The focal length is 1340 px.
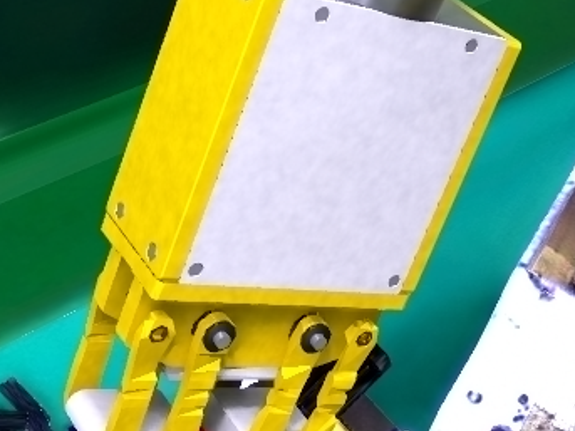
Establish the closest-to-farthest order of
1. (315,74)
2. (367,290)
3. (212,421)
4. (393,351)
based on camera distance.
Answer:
1. (315,74)
2. (367,290)
3. (212,421)
4. (393,351)

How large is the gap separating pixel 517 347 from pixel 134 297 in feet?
1.222

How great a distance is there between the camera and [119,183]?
1.282 feet

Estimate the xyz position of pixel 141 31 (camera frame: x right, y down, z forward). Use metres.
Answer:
(-0.106, -0.134, 0.980)

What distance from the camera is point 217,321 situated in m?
0.391

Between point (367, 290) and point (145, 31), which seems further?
point (145, 31)

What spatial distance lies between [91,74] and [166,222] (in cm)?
59.3

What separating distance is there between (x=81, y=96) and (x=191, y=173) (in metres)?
0.585

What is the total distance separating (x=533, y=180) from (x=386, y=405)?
0.231m

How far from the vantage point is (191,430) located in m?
0.409

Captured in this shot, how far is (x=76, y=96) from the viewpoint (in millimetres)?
927

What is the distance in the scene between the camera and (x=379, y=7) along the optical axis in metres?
0.357

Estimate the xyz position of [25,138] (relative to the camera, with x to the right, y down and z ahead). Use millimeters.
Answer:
(-172, -51, 894)

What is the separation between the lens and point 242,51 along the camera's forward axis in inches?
13.50

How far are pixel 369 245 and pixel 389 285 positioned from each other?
0.064 feet

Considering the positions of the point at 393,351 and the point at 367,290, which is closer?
the point at 367,290

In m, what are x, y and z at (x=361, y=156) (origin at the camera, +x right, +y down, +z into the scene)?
(0.021, -0.017, 0.380)

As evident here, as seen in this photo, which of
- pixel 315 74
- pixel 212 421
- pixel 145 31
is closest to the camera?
pixel 315 74

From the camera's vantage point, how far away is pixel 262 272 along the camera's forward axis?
38.5 centimetres

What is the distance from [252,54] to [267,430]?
0.445 ft

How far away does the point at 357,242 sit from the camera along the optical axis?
0.397 m

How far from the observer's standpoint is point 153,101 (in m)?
0.378
